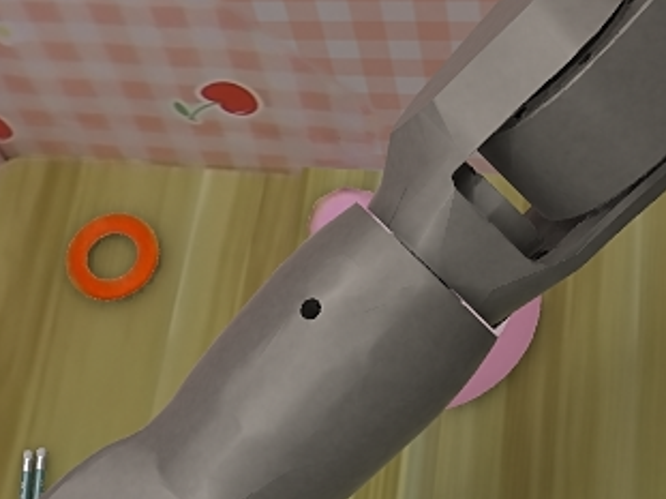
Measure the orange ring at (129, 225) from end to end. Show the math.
Physical size ~ 7.5 cm
Opposite edges: (66, 256), (157, 256)
Size in the image = 157 - 66 = 91 px
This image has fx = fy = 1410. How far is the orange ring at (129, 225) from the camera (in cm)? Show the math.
Depth = focal length * physical size / size in the image = 1410 * 7.5 / 91 = 116.2 cm
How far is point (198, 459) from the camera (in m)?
0.655
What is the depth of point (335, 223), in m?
0.665
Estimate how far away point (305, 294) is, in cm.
64.6
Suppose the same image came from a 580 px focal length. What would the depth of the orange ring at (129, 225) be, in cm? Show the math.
Depth = focal length * physical size / size in the image = 580 * 7.5 / 91 = 47.8 cm
